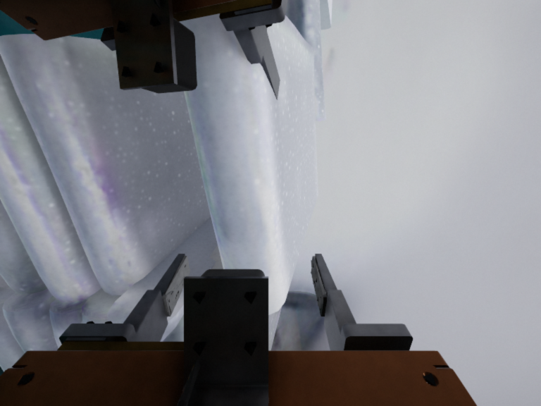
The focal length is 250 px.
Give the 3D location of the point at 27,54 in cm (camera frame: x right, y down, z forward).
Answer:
(-14.9, -9.1, 15.3)

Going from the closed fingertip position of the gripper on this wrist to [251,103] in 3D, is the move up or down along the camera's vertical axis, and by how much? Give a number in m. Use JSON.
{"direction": "up", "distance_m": 0.101}

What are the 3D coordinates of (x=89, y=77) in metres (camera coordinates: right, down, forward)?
(-0.129, -0.089, 0.178)

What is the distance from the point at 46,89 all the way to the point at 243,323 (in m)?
0.196

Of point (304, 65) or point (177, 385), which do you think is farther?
point (304, 65)

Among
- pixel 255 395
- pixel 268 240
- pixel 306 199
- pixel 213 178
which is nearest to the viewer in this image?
pixel 255 395

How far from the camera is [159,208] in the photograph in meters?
0.265

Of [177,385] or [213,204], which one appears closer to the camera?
[177,385]

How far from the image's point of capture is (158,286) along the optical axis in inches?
5.63

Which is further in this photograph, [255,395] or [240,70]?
[240,70]

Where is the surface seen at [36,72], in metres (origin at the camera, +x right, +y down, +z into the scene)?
(-0.148, -0.082, 0.158)

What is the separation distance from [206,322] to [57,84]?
0.187 meters

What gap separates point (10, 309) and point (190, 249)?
0.529 ft

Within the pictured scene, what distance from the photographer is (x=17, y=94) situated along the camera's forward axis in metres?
0.167

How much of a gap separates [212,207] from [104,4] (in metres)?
0.116

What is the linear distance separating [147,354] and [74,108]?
6.81 inches

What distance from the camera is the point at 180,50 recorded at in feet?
0.324

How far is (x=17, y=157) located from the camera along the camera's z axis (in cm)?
18.0

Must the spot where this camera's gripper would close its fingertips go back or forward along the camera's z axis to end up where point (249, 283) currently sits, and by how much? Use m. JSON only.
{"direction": "back", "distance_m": 0.095}

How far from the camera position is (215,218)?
0.180 meters

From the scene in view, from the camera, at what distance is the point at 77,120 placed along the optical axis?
177 millimetres

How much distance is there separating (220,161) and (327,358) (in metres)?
0.117

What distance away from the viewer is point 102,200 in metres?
0.203

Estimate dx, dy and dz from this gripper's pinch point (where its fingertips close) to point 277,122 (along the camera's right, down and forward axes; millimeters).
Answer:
(19, -100, 5)

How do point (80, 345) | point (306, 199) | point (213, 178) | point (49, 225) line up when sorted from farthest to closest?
point (306, 199) > point (49, 225) > point (213, 178) > point (80, 345)

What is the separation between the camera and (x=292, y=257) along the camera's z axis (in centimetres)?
25.1

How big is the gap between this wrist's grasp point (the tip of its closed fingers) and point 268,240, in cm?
2.2
